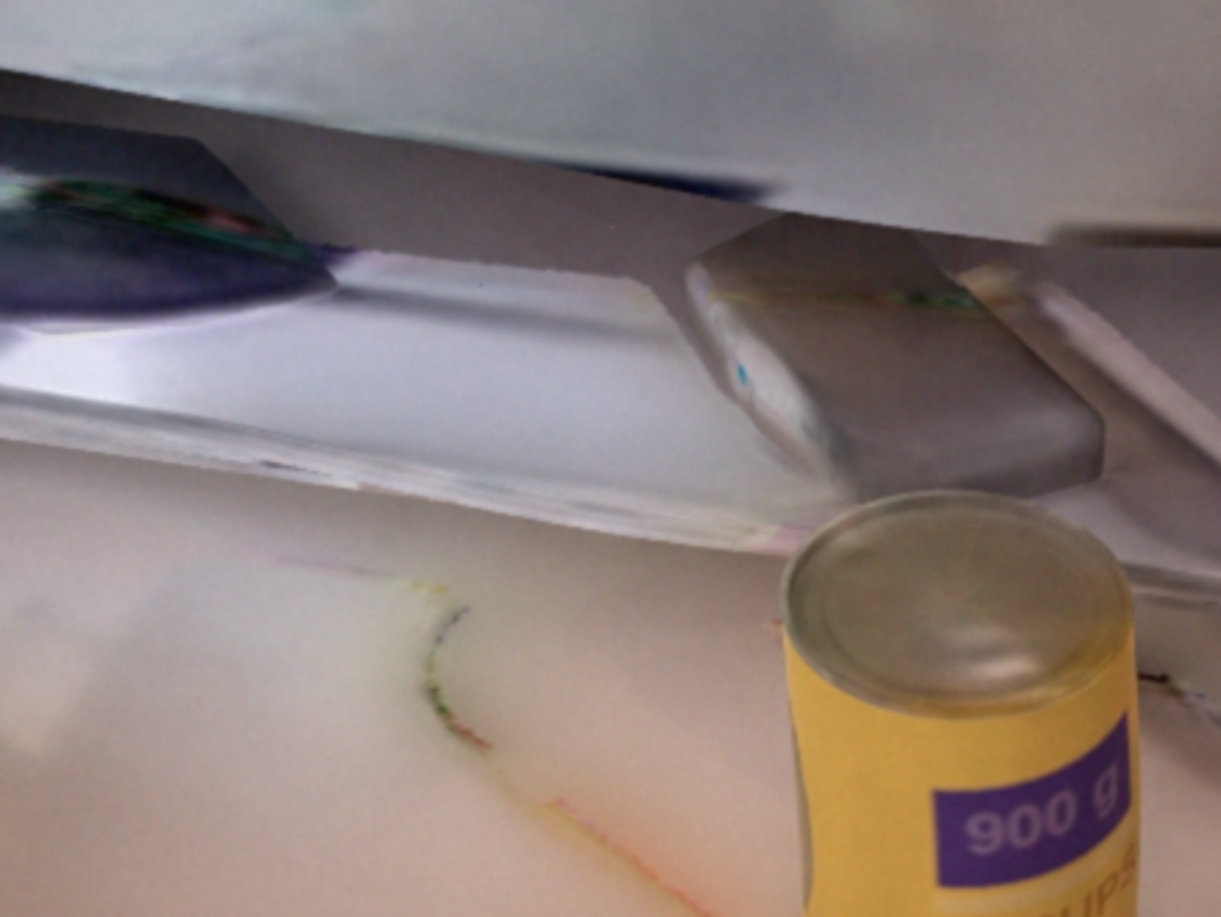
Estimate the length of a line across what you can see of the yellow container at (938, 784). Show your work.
Actual span ≈ 9.6 cm
Edge pixels: (794, 790), (1139, 775)
Span in the image = √((1139 - 794)² + (790 - 775)²) = 345 px
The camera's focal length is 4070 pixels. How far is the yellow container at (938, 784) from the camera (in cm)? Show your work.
Distance = focal length × actual span / span in the image = 4070 × 9.6 / 345 = 113.3 cm
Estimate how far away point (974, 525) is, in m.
1.14
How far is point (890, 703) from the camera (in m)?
1.08
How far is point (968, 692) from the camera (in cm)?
108.7
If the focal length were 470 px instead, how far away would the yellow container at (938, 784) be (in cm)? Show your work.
Distance = focal length × actual span / span in the image = 470 × 9.6 / 345 = 13.1 cm
